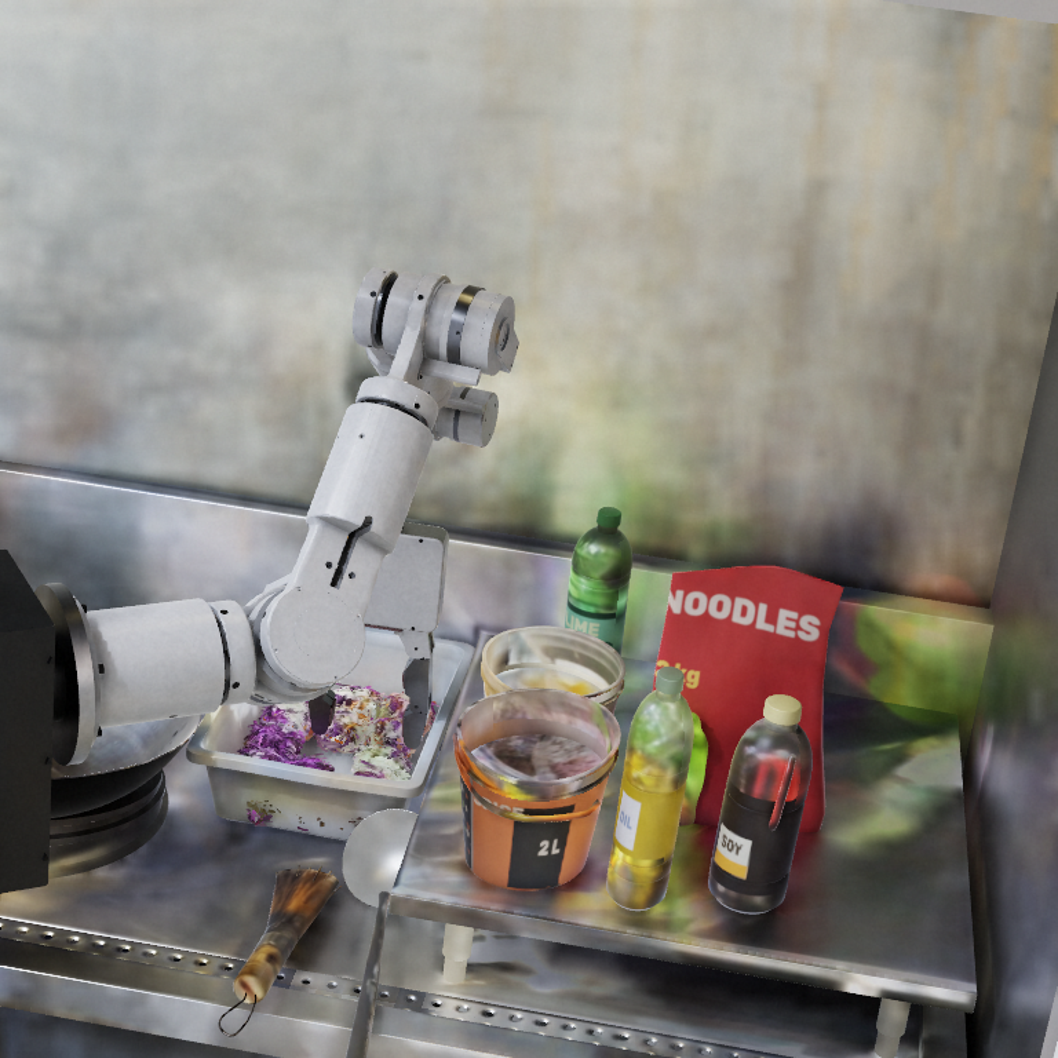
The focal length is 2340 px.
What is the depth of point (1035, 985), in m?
2.279
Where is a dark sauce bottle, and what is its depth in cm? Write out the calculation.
Position in the image: (770, 747)
Edges: (721, 808), (800, 825)
Size in pixels = sqrt((800 - 721)^2 + (825 - 808)^2) = 81 px
Actual size ≈ 8.7 cm
Distance from the camera = focal length * actual size / size in pixels = 2340 * 8.7 / 81 = 251.3 cm
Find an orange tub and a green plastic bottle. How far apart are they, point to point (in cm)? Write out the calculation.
Orange tub: pixel (511, 772), depth ≈ 260.0 cm
Green plastic bottle: pixel (604, 580), depth ≈ 291.2 cm
Difference across the image ≈ 23.5 cm
Depth difference = 291.2 - 260.0 = 31.2 cm
Distance = sqrt(difference across the image^2 + depth difference^2) = sqrt(23.5^2 + 31.2^2) = 39.1 cm
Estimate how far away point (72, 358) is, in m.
3.085
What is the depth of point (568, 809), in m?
2.521
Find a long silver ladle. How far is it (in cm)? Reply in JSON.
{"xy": [378, 847], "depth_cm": 278.5}
